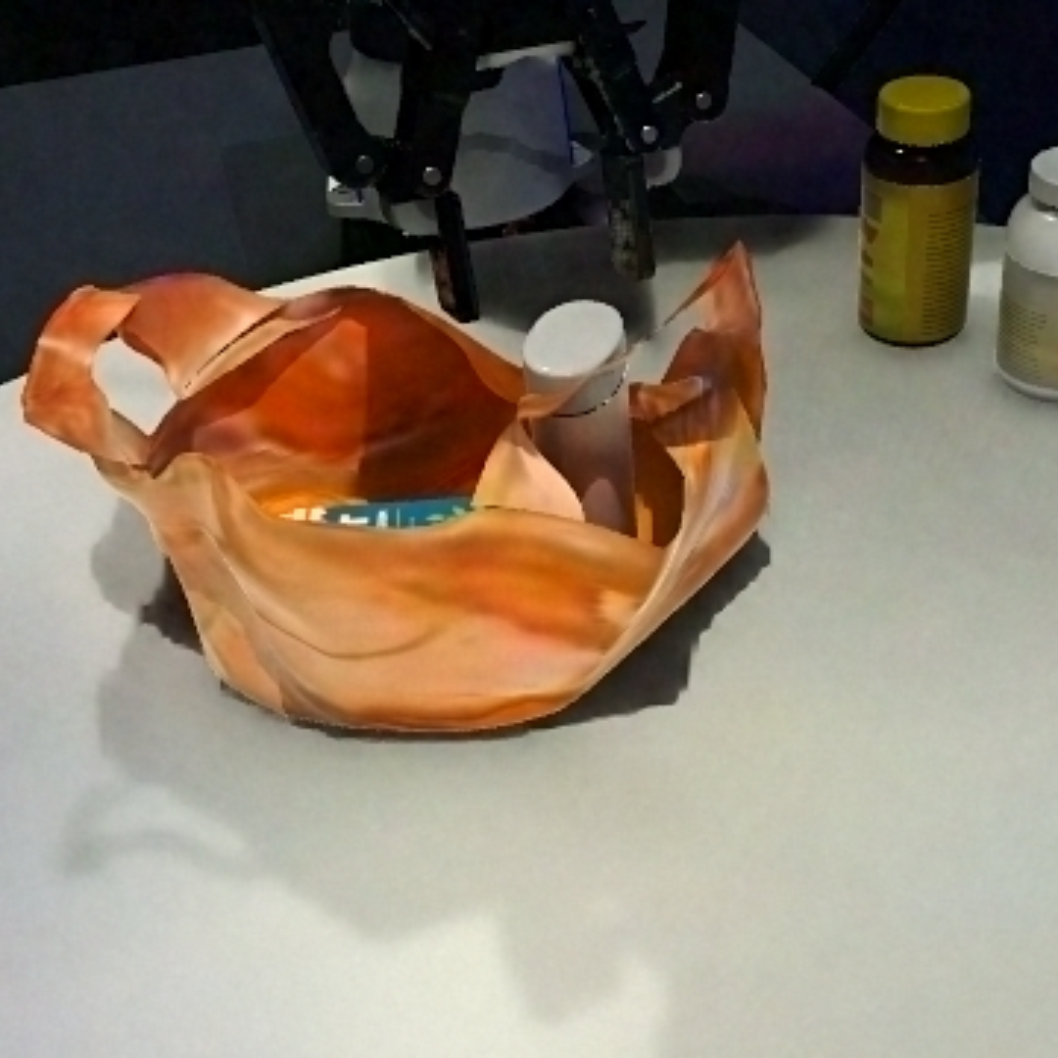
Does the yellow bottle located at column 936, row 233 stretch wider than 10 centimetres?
No
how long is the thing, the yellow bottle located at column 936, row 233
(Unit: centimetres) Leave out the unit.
9
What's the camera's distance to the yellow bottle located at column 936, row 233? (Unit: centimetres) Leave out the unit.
63
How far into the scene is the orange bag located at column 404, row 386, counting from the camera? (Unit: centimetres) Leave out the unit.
60
